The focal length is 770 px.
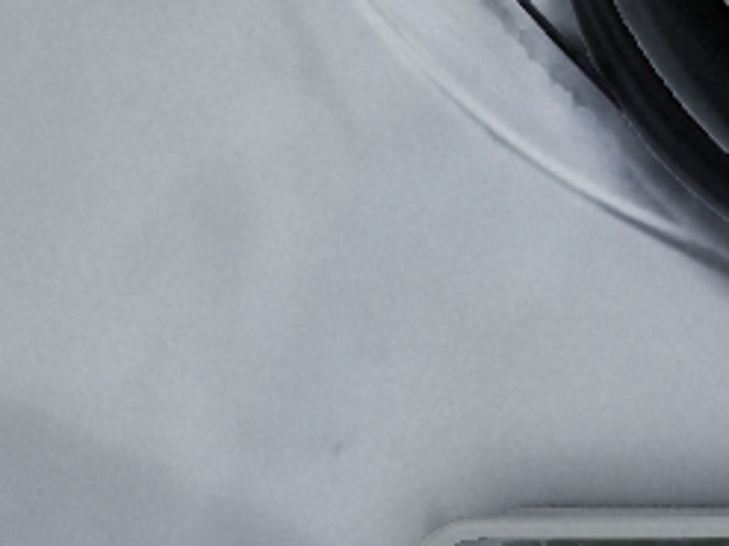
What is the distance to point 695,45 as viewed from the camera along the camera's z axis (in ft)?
0.54

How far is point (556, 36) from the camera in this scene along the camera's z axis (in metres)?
0.24

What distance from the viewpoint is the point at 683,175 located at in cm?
22.2

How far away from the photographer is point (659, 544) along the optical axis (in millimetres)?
228
